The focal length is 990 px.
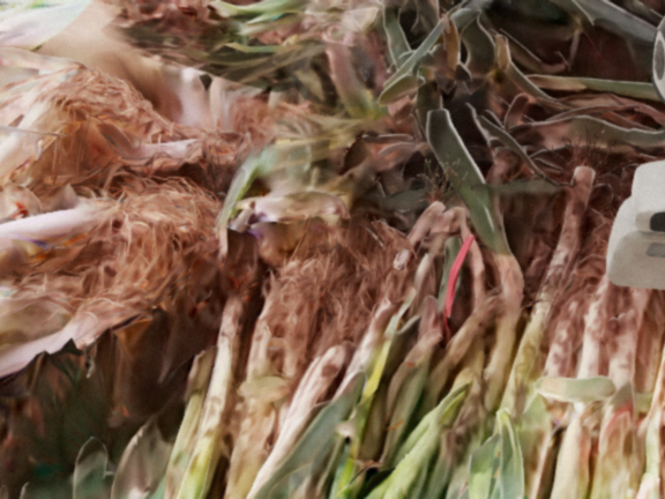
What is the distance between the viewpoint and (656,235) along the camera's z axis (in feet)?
2.583

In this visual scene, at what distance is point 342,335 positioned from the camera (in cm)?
90.0

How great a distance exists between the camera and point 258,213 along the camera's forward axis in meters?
0.958

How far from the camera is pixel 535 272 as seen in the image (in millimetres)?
937

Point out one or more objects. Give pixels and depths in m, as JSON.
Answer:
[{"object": "dark green leaf strip", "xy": [448, 135], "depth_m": 1.029}]

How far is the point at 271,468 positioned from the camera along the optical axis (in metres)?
0.806

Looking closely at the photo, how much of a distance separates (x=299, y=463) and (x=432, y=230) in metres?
0.287

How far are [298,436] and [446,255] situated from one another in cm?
23.5

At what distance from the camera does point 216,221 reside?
3.218 feet

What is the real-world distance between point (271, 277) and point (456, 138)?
0.799ft

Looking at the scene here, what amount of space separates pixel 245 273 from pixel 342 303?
0.102 m

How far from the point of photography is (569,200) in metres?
0.981

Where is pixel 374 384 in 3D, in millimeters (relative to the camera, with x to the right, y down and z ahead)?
(37, 117, 864)

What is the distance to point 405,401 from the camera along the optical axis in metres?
0.876

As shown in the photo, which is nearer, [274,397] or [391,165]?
[274,397]

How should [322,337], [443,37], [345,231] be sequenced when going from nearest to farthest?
[322,337] < [345,231] < [443,37]

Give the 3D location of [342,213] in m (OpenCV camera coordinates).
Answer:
(0.010, -0.036, 0.969)

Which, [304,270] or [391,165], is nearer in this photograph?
[304,270]
